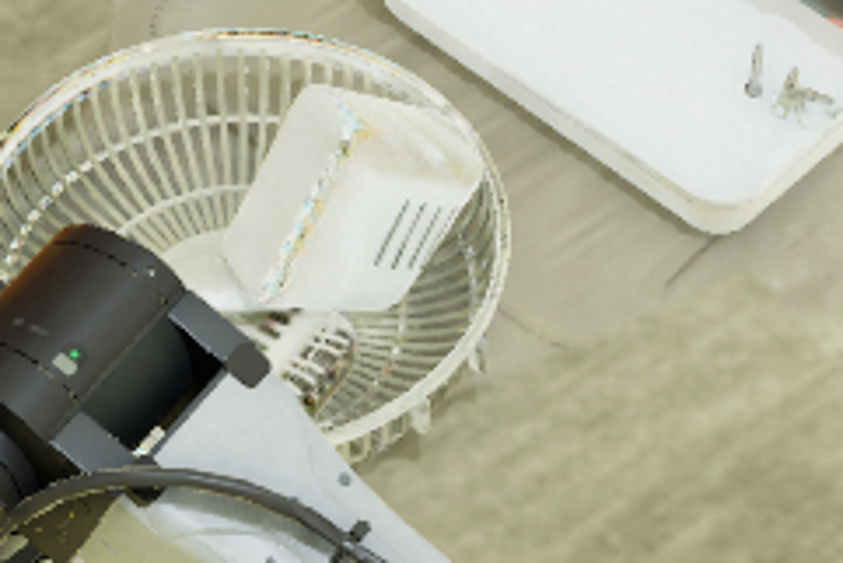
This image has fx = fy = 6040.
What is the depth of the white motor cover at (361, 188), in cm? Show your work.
True size ≈ 8.9 cm
Edge pixels: (300, 307), (405, 105)
Size in pixels = √((405 − 300)² + (307 − 105)²) = 228 px
Depth = focal length × true size ÷ size in pixels = 6040 × 8.9 ÷ 228 = 235.8 cm
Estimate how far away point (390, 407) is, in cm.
229.5
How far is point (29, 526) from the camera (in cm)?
168.2
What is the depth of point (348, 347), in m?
2.354
